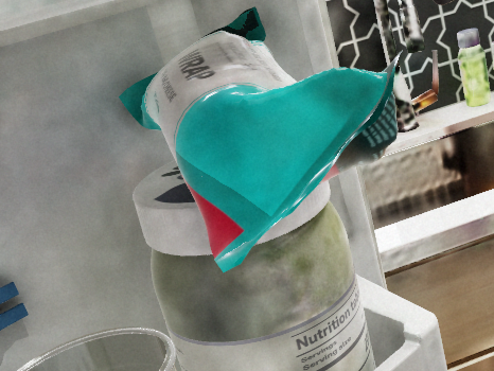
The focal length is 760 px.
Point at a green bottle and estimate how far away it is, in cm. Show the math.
Pixel: (475, 91)
Endpoints: (467, 28), (478, 105)
Size in the image = sqrt((478 - 467)**2 + (105 - 28)**2) = 78 px
Real size ~ 17.3 cm
Distance = focal length * real size / size in the image = 760 * 17.3 / 78 = 168.6 cm
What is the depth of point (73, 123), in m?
0.33
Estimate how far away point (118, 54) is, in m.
0.34
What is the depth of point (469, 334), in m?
1.28
